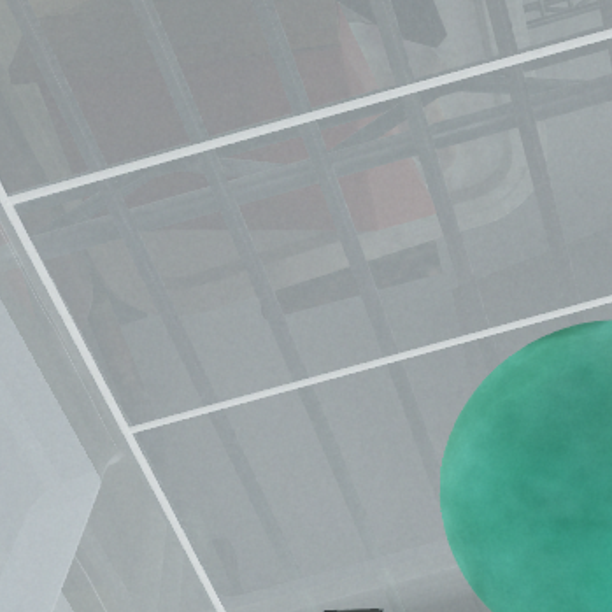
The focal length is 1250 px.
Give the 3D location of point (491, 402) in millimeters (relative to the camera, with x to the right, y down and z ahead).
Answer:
(35, 18, 233)

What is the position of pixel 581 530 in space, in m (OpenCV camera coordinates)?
(0.047, 0.038, 0.214)

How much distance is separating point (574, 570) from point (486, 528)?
1.7 centimetres

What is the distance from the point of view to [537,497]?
0.22 metres

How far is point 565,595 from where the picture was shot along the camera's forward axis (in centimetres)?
22.0

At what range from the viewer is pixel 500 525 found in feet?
0.73

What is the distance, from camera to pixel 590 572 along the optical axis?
215 mm

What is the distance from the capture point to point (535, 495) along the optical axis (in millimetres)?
217

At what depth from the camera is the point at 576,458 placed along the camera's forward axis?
0.709ft

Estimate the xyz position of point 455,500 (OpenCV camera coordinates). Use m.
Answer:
(0.028, 0.036, 0.231)

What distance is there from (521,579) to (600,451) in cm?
2.7

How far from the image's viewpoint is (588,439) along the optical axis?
217mm

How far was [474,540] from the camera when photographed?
227 millimetres

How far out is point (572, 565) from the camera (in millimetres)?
216
